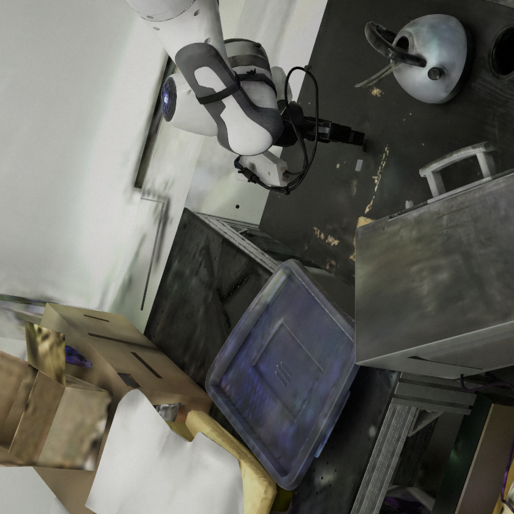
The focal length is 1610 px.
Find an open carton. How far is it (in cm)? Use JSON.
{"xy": [26, 393], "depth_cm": 286.3}
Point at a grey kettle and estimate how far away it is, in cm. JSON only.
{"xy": [426, 78], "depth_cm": 243.7}
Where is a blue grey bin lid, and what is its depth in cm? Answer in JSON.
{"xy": [260, 378], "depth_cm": 256.7}
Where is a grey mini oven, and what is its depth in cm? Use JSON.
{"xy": [475, 279], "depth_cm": 203.2}
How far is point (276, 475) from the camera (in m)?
2.421
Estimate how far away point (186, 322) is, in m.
2.907
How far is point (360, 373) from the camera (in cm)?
243.0
